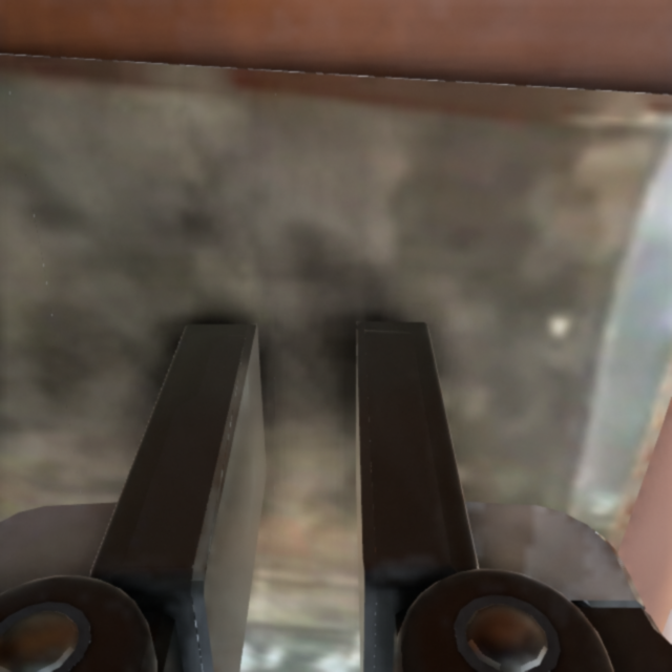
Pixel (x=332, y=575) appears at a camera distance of 10.6 centimeters.
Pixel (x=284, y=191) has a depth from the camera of 7.6 centimeters.
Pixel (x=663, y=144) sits 7.5 centimeters from the camera.
